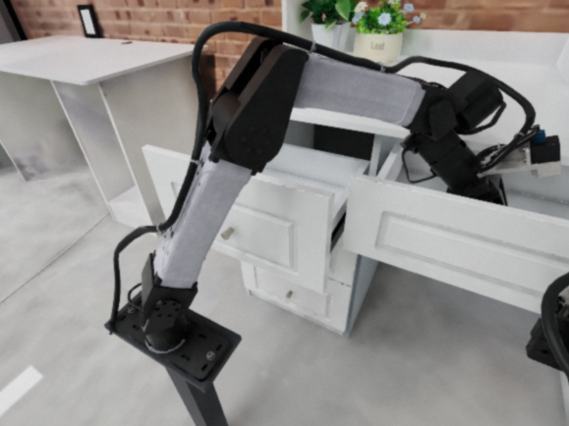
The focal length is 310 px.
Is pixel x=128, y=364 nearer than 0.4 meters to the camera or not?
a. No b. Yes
a. No
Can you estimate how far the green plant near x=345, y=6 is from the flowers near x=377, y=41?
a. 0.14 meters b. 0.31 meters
a. 0.14 meters
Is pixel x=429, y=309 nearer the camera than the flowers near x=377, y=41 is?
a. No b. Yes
a. No
